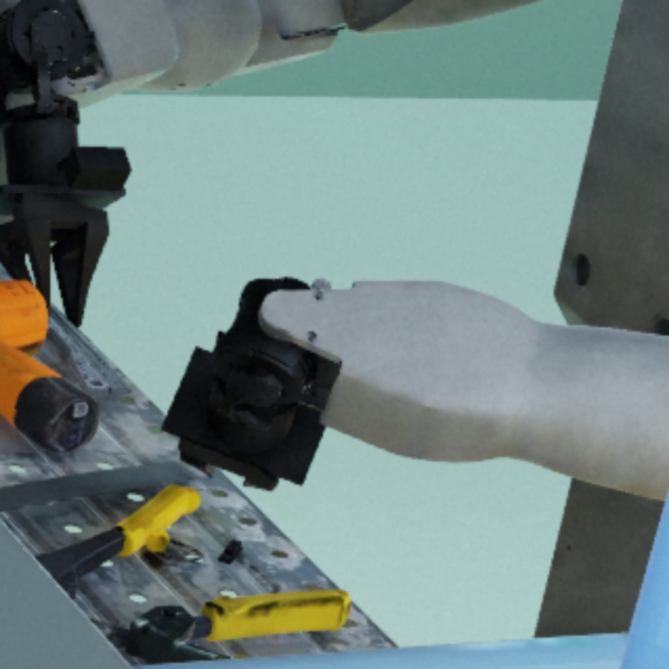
**Question:** Please tell me the depth of the orange cordless drill at [1, 324] as seen from the camera. I need it in m.
**Answer:** 3.37m

**Question:** In this picture, how far from the camera is the yellow handled cutters at [158, 632]? I need it in m.
**Answer:** 2.98m

**Question:** is the spot at pixel [632, 279] more distant from the lens than the spot at pixel [382, 405]
**Answer:** Yep

**Question:** Compute the depth of the grey flat metal strip at [78, 481] in camera coordinates. I need it in m.
**Answer:** 3.20m

**Question:** Please tell me the depth of the spot at pixel [45, 334] as seen from the camera. I need it in m.
**Answer:** 3.40m

**Question:** What is the distance between the camera and the spot at pixel [667, 158]? I need it in m.
**Answer:** 3.47m

**Question:** Kindly provide the distance between the grey flat metal strip at [78, 481] and the orange cordless drill at [1, 324]. I need it in m.
**Answer:** 0.21m

**Question:** Distance of the yellow handled cutters at [158, 632] relative to the spot at pixel [632, 279]? I need it in m.
**Answer:** 0.67m

